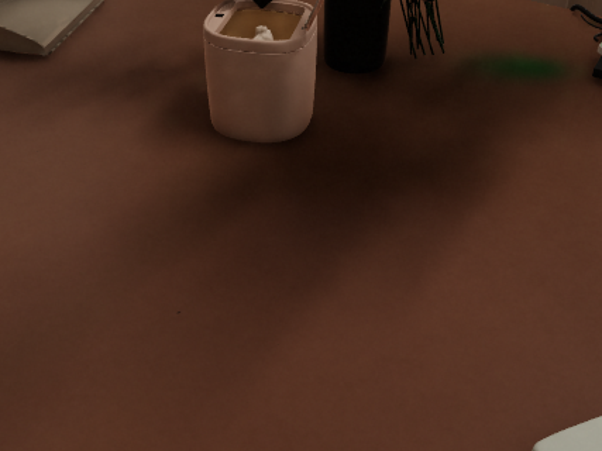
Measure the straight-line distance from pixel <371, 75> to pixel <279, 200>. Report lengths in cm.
31.0
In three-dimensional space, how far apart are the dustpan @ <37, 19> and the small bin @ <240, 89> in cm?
47.3
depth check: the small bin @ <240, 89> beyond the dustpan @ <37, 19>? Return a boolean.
False
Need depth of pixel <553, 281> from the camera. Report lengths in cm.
73.1
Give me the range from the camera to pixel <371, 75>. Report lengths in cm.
104.7
